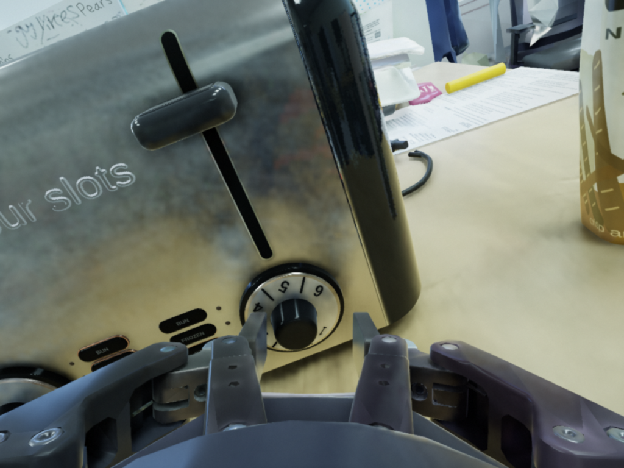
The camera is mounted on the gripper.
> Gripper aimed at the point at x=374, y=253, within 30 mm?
No
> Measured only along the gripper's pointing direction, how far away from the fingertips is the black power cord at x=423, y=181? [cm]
18.2 cm more.
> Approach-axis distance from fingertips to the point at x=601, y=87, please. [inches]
0.7 in in the pointing direction.
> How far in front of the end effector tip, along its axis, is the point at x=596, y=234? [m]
About 0.052 m along the axis.
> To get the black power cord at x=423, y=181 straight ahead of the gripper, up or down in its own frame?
Move the gripper up.
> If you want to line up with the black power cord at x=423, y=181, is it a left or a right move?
For the black power cord at x=423, y=181, it's right.
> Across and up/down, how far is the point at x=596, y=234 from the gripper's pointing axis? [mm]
Shift 174 mm right and 41 mm up.
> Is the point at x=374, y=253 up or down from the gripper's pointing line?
Move the gripper up.
